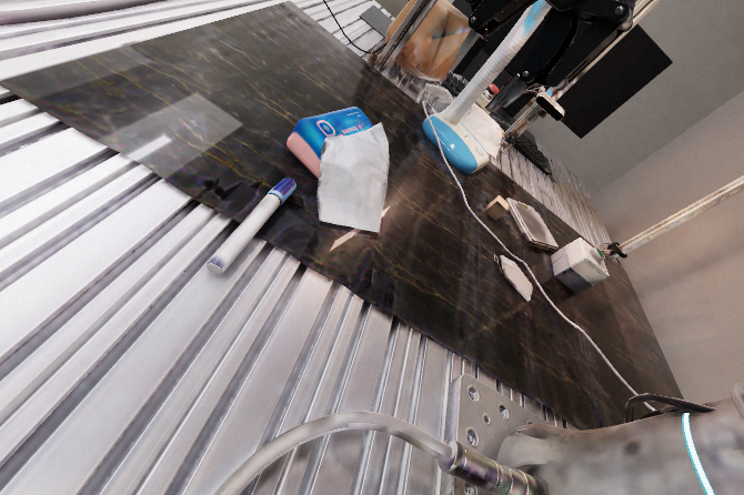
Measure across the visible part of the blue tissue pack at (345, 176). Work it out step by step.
Actual span ~ 16.5 cm
Edges: (330, 112), (357, 228)
Span in the image = sqrt((357 - 330)**2 + (228 - 112)**2) = 119 px
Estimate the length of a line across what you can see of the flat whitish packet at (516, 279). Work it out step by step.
Actual span ~ 8.5 cm
Edges: (499, 257), (530, 297)
Span in the image = sqrt((530 - 499)**2 + (297 - 257)**2) = 51 px
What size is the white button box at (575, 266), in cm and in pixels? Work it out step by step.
Actual span ~ 9.8 cm
Edges: (557, 278), (601, 252)
Span in the image = sqrt((601 - 557)**2 + (278 - 252)**2) = 51 px
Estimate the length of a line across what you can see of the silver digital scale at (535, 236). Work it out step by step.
Actual span ~ 12.9 cm
Edges: (516, 200), (545, 249)
Span in the image = sqrt((545 - 516)**2 + (249 - 200)**2) = 57 px
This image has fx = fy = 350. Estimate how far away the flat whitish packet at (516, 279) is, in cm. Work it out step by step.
Distance = focal length * actual span / span in the image = 350 * 8.5 / 51 = 58.3 cm
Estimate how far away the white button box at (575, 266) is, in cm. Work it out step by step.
Distance = focal length * actual span / span in the image = 350 * 9.8 / 51 = 67.3 cm
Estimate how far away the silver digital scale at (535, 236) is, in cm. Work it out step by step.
Distance = focal length * actual span / span in the image = 350 * 12.9 / 57 = 79.2 cm
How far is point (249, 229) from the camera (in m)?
0.335
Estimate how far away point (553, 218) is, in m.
0.933
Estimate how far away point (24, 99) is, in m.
0.299
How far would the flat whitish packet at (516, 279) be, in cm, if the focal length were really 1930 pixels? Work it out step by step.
Distance = focal length * actual span / span in the image = 1930 * 8.5 / 51 = 321.7 cm
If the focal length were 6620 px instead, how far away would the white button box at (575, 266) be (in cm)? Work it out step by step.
Distance = focal length * actual span / span in the image = 6620 * 9.8 / 51 = 1272.1 cm
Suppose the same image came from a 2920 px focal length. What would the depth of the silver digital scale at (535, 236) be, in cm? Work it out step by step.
Distance = focal length * actual span / span in the image = 2920 * 12.9 / 57 = 660.8 cm
